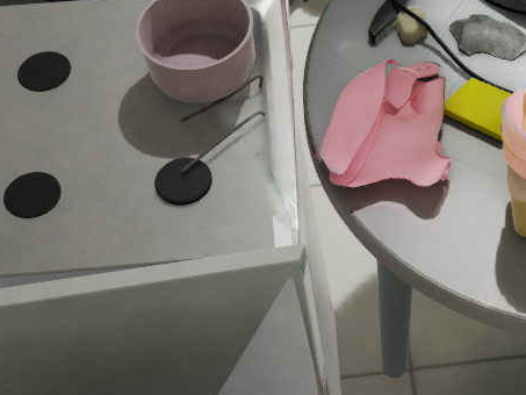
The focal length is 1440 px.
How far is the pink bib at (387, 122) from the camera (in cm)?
210.3
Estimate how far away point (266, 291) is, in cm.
185.7
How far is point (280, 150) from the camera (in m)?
1.939
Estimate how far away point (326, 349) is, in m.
2.384
